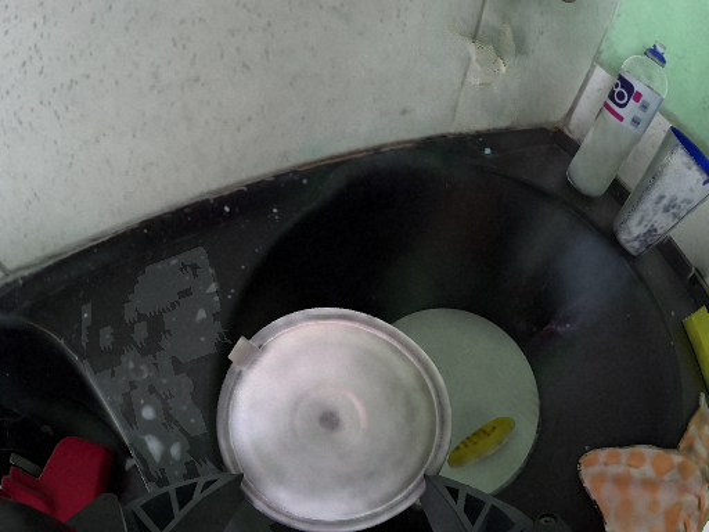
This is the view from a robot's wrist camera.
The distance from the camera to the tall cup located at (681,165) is 18.6cm.
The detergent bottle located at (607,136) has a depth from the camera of 27.5cm.
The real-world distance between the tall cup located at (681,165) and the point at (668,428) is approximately 27.8cm.
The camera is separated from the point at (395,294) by 40.1cm.
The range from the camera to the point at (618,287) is 30.7cm.
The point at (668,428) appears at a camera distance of 18.9cm.
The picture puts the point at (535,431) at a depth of 32.8cm.
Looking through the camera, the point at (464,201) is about 37.5cm away.
